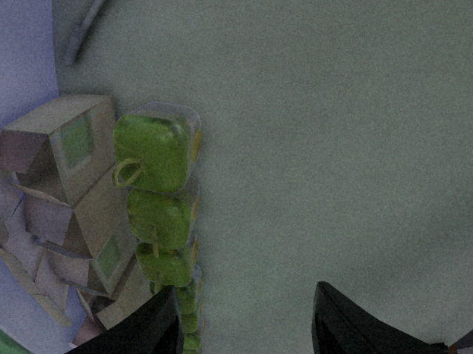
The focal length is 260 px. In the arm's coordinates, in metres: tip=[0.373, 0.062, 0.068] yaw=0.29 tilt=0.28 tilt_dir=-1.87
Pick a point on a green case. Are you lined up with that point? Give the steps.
Green case: pixel (163, 217)
Where the gripper would land: (266, 163)
Gap right in the picture ≈ -0.061 m
Gap up in the picture ≈ -0.017 m
Picture right, in the arm's axes = (cos(yaw), sin(yaw)) = (cos(0.29), sin(0.29)) = (0.958, 0.286)
Picture up, in the arm's axes = (-sin(yaw), cos(yaw)) = (-0.286, 0.958)
Move = gap right × picture right + gap up × picture up = -0.061 × (0.958, 0.286) + (-0.017) × (-0.286, 0.958) = (-0.054, -0.034) m
Target = tip + move = (0.373, 0.062) + (-0.054, -0.034) = (0.319, 0.028) m
Length of the move = √((-0.054)² + (-0.034)²) = 0.064 m
Lined up (within 0.02 m)? 0.064 ≥ 0.02, so no
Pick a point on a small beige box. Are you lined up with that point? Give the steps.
Small beige box: pixel (61, 171)
Where the gripper would land: (266, 163)
Gap right in the picture ≈ -0.109 m
Gap up in the picture ≈ 0.026 m (measured in the arm's xy plane; from this camera angle, the point appears below the landing spot)
Picture right, in the arm's axes = (cos(yaw), sin(yaw)) = (cos(0.29), sin(0.29)) = (0.958, 0.286)
Picture up, in the arm's axes = (-sin(yaw), cos(yaw)) = (-0.286, 0.958)
Move = gap right × picture right + gap up × picture up = -0.109 × (0.958, 0.286) + 0.026 × (-0.286, 0.958) = (-0.112, -0.006) m
Target = tip + move = (0.373, 0.062) + (-0.112, -0.006) = (0.261, 0.056) m
Length of the move = √((-0.112)² + (-0.006)²) = 0.112 m
Lined up (within 0.02 m)? 0.112 ≥ 0.02, so no
